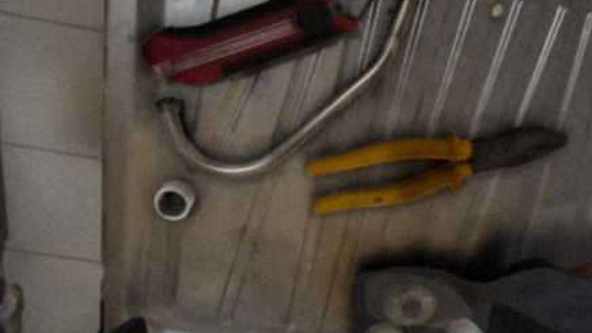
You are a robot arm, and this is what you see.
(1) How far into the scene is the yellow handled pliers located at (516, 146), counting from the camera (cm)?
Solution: It's roughly 34.8 centimeters from the lens.
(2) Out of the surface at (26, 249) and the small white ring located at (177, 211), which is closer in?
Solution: The nearer one is the small white ring located at (177, 211).
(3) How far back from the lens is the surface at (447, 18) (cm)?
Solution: Its depth is about 32.8 centimeters.
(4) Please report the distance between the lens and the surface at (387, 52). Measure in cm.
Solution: Close to 32.1 centimeters.
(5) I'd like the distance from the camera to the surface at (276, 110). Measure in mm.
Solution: Roughly 351 millimeters.
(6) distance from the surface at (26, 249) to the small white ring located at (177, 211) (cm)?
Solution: The distance is about 126.9 centimeters.
